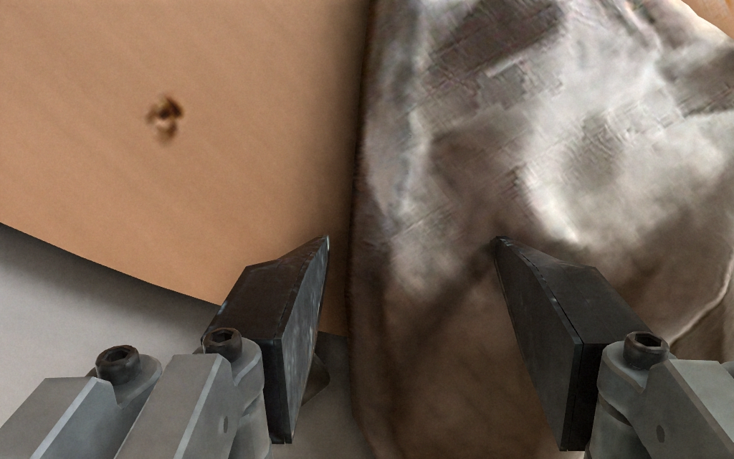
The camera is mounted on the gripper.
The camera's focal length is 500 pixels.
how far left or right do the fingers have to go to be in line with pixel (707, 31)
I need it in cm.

The sideways correction needed to align the end effector with pixel (707, 31) is 7.3 cm right.

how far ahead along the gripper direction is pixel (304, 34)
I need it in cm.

To be level with pixel (304, 34), the gripper must still advance 1.7 cm.

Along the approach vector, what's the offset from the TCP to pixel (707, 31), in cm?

The remaining forward travel before the fingers are even with pixel (707, 31) is 1.6 cm.

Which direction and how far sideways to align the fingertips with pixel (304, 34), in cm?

In the left-right direction, pixel (304, 34) is displaced from the claw by 2.9 cm left.

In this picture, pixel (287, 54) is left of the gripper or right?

In this image, pixel (287, 54) sits on the gripper's left.

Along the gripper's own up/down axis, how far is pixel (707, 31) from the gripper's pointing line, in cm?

Viewed through the wrist-mounted camera, pixel (707, 31) is displaced vertically from the gripper's boresight by 5.3 cm up.

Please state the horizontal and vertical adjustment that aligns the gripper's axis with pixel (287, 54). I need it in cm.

The alignment correction needed for pixel (287, 54) in the end effector's frame is 3.3 cm left and 4.8 cm up.

